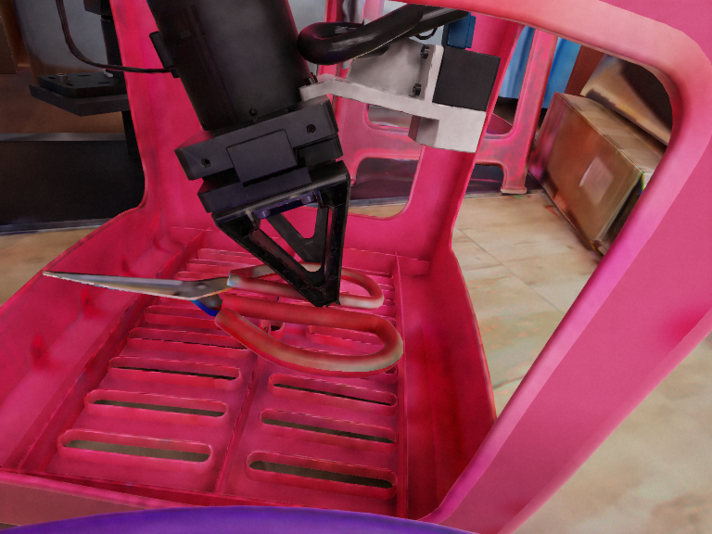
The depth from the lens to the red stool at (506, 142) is 59.3 cm.
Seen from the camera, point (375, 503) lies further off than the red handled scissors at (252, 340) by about 4.0 cm.
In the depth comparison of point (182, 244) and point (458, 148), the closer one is point (458, 148).
